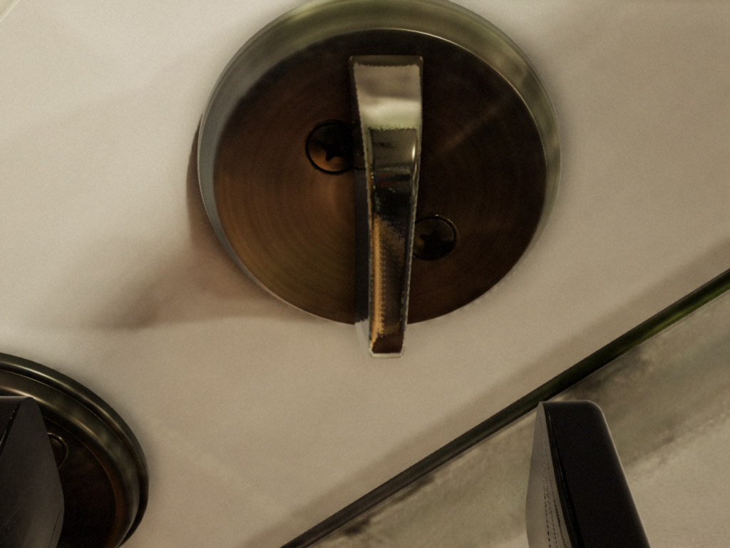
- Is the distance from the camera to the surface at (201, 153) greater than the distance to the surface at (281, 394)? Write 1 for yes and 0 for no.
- 0
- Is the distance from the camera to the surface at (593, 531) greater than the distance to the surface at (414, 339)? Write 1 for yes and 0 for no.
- 0
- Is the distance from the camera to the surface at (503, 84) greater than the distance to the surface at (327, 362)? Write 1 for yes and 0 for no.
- 0
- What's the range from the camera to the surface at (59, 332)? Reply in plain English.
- Somewhere near 17.2 cm.
